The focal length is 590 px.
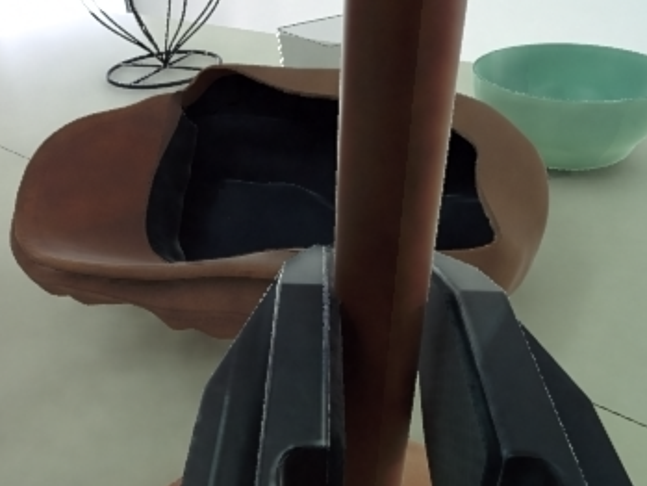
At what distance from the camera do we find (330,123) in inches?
15.20

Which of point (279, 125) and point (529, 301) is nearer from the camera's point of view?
point (529, 301)

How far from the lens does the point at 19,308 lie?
1.006 feet

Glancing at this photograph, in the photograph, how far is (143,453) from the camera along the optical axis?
23.0 centimetres

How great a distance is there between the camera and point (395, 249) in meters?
0.067

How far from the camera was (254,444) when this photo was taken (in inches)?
2.44

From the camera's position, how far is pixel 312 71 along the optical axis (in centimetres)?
34.5

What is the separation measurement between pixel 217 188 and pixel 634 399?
0.237m

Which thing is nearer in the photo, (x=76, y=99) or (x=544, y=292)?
(x=544, y=292)

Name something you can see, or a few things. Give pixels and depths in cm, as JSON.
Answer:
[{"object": "green bowl", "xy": [532, 86], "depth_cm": 46.6}]

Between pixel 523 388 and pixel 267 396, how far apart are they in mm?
26

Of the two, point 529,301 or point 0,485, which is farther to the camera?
point 529,301

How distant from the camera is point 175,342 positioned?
282 mm

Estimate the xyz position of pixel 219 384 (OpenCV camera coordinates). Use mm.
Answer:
(-12, 16, 69)

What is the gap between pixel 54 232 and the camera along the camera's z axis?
250 millimetres

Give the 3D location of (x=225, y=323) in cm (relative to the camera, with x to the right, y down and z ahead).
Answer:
(-3.5, 2.8, 20.7)

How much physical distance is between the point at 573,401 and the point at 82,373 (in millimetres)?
244

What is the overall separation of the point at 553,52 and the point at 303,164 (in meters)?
0.226
